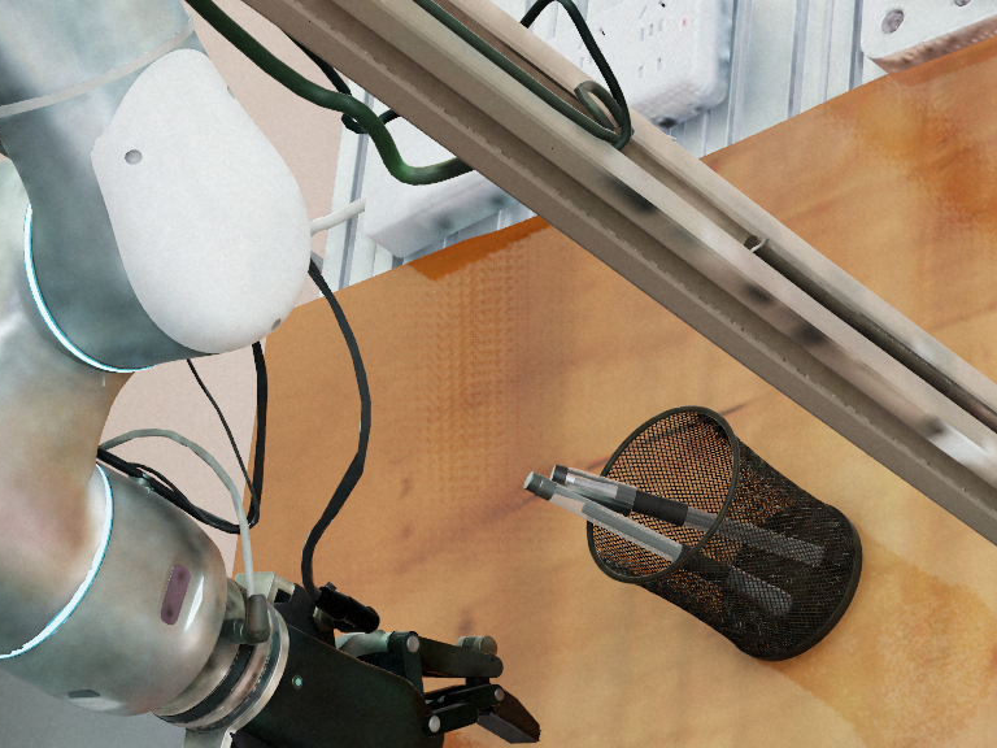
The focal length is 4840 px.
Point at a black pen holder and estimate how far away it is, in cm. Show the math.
Pixel: (818, 585)
Endpoints: (672, 603), (778, 471)
Size in the image = sqrt((778 - 672)^2 + (603 - 471)^2) = 169 px
True size ≈ 8.0 cm
Depth = focal length * true size / size in the image = 4840 * 8.0 / 169 = 229.1 cm
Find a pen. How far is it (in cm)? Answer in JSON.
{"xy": [626, 500], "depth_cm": 229.1}
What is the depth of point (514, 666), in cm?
244.4
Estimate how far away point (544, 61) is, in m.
1.37
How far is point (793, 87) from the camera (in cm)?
251.2
